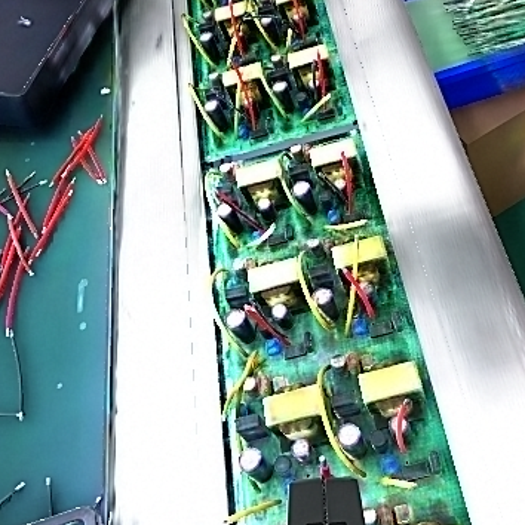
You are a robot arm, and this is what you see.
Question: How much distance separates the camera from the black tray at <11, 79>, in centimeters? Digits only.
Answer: 42.5

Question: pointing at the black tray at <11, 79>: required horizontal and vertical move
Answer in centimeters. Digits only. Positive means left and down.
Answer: [18.6, -6.1]

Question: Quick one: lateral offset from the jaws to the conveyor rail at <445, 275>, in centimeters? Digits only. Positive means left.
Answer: -6.4

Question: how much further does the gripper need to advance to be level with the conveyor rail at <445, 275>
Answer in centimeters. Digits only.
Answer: 14.3

